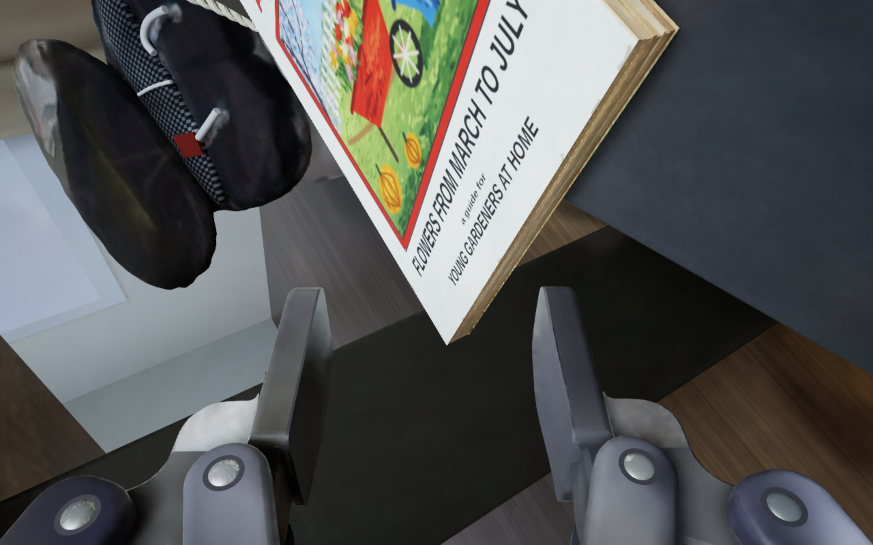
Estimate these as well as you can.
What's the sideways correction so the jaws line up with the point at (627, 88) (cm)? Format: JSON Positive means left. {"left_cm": -3.5}
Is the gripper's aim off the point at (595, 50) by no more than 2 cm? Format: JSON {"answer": false}
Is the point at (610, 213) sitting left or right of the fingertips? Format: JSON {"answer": "right"}
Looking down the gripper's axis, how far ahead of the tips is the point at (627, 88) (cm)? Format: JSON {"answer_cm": 0.9}
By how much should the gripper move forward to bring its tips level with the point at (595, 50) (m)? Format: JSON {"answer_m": 0.008}
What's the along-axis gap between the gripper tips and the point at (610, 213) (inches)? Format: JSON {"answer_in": 0.4}
